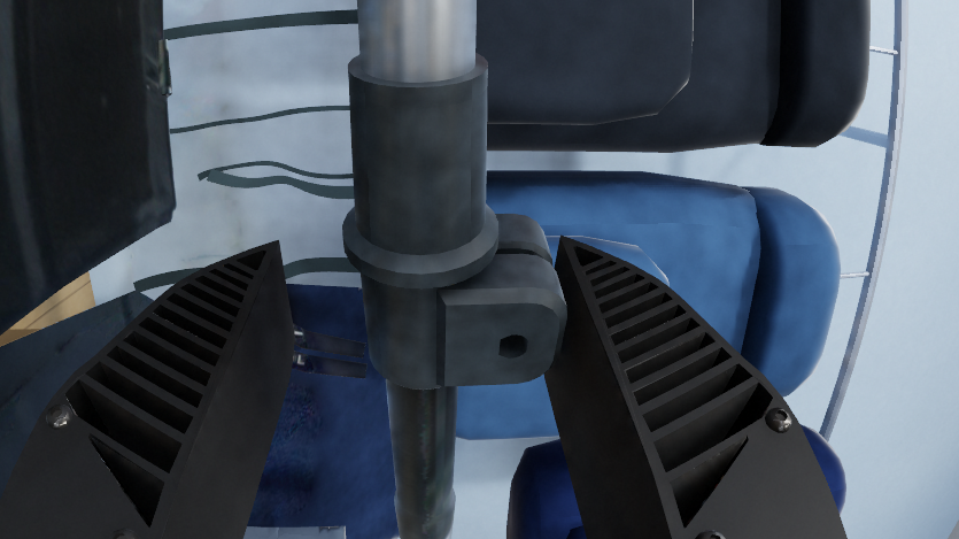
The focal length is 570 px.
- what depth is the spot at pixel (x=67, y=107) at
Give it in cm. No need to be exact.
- The camera is 24 cm from the spot at pixel (x=67, y=107).
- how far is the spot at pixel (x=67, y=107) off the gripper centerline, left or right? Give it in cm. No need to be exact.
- 17 cm to the left, approximately.
